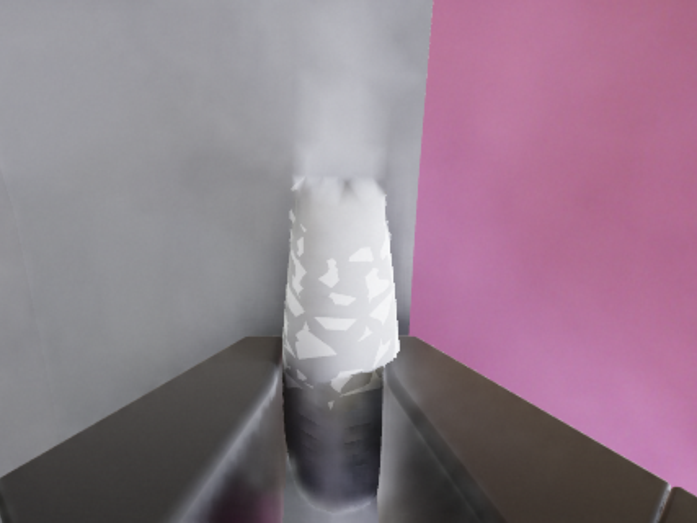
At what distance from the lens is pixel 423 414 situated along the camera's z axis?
0.048 meters

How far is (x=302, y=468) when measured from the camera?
6.5 centimetres

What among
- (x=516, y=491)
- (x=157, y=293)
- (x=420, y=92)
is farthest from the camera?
(x=157, y=293)

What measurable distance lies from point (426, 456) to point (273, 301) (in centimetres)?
3.2

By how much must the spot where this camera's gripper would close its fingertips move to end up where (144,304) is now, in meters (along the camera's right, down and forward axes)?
(-0.023, -0.006, 0.011)

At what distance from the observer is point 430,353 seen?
63 mm

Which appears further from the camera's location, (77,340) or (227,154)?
(77,340)

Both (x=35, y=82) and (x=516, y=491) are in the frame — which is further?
(x=35, y=82)

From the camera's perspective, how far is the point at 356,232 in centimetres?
6.2

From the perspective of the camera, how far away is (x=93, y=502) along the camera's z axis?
3.5cm

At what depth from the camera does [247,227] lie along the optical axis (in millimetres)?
71

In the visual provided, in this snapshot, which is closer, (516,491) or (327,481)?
(516,491)

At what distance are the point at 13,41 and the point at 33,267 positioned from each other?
28mm

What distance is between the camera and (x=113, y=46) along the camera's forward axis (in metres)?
0.072

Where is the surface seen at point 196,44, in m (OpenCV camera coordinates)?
(-0.014, -0.020, 0.067)

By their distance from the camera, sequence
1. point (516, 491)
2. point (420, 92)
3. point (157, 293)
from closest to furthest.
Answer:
point (516, 491), point (420, 92), point (157, 293)

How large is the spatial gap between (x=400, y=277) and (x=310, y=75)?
0.020 metres

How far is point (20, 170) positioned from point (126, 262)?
0.66 inches

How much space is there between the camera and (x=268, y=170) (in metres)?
0.067

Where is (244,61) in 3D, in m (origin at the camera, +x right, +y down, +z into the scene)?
(-0.009, -0.018, 0.065)

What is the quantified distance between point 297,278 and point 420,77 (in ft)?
0.064

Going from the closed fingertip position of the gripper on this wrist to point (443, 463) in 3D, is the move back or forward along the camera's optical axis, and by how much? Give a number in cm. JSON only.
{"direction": "back", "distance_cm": 3.2}

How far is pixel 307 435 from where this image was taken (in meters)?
0.062

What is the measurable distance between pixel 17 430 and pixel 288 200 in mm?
69

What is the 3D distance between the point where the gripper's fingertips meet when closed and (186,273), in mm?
20

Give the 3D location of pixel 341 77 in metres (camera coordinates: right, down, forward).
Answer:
(-0.001, -0.016, 0.063)
